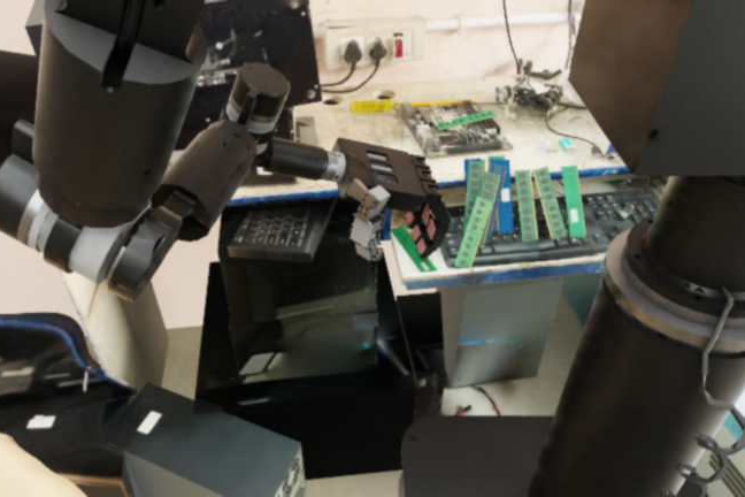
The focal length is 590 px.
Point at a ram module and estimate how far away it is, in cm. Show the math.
Location: (523, 180)
Edges: (522, 170), (530, 241)
Apparent size = sqrt((530 - 522)**2 + (241 - 170)**2) = 71 px
Physical size ~ 13.1 cm
Depth = focal length * physical size / apparent size = 590 * 13.1 / 71 = 108.9 cm
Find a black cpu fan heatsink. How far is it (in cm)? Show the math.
Location: (534, 106)
Edges: (512, 100), (555, 106)
Apparent size = sqrt((555 - 512)**2 + (106 - 100)**2) = 43 px
Physical size ~ 8.5 cm
Depth = focal length * physical size / apparent size = 590 * 8.5 / 43 = 116.6 cm
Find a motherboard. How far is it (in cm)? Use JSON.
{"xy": [436, 144], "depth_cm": 115.7}
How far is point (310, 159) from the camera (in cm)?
85.5
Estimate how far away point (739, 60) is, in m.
0.37
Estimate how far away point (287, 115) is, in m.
1.00
